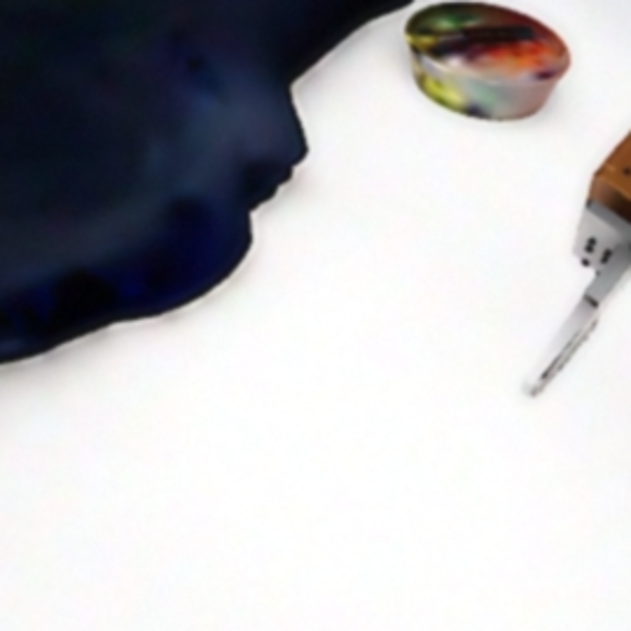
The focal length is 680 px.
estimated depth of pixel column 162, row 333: 47cm.
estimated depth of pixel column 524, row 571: 37cm.
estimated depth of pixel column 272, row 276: 50cm.
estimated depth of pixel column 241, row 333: 47cm.
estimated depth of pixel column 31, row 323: 37cm.
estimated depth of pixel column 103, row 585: 36cm.
